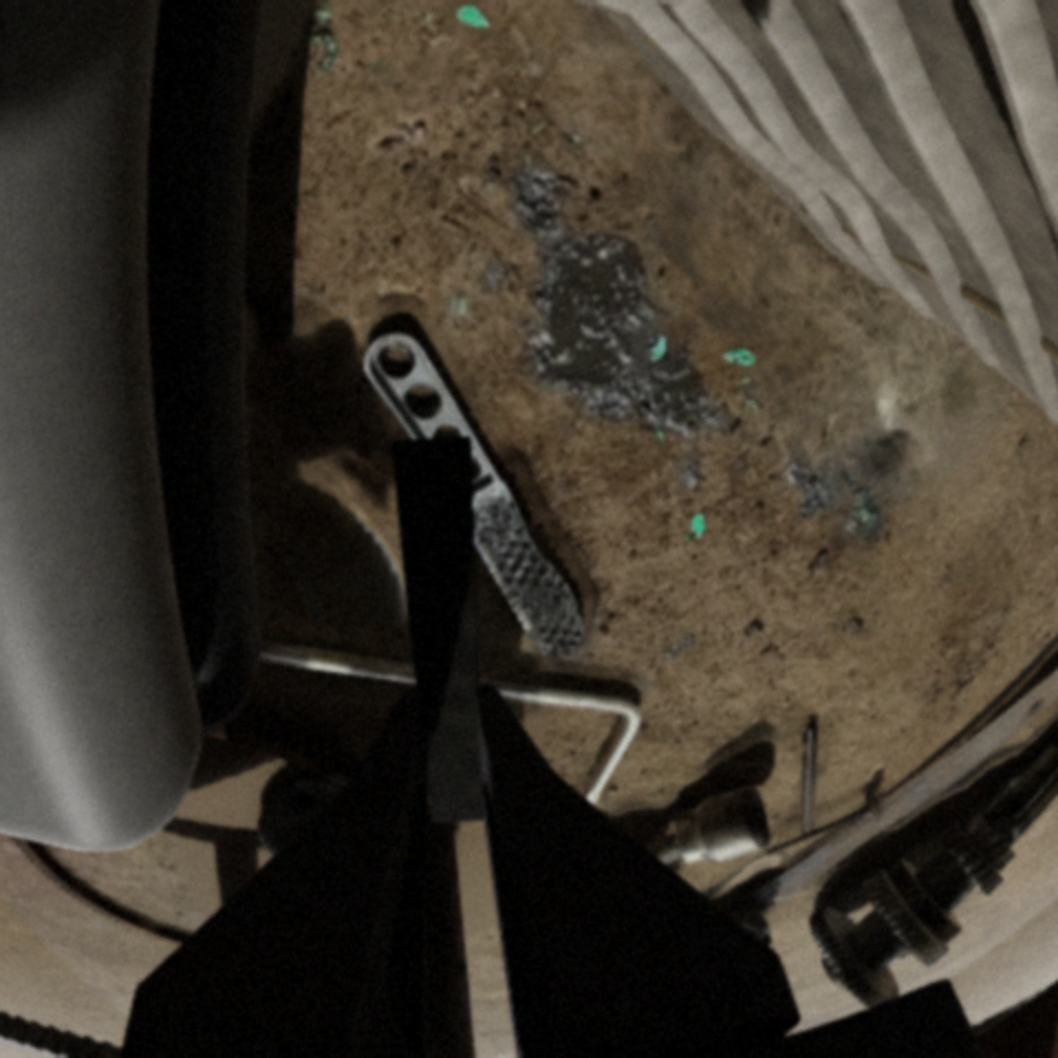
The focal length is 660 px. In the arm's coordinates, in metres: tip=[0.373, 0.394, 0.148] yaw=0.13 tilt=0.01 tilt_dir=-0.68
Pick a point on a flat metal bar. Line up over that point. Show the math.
Flat metal bar: at (497, 516)
Spot straight below the gripper: (434, 370)
Error right in the image ≈ 0.029 m
Error up in the image ≈ -0.081 m
Image right, in the arm's axes = (cos(yaw), sin(yaw)) = (cos(0.13), sin(0.13)) = (0.992, 0.130)
Image up, in the arm's axes = (-sin(yaw), cos(yaw)) = (-0.130, 0.992)
Move = error right × image right + error up × image up = 0.029 × (0.992, 0.130) + (-0.081) × (-0.130, 0.992) = (0.039, -0.077) m
Goal = tip + move = (0.373, 0.394) + (0.039, -0.077) = (0.412, 0.317) m
Length of the move = √(0.039² + (-0.077)²) = 0.086 m
Lined up to begin with (within 0.02 m)? 0.086 ≥ 0.02, so no
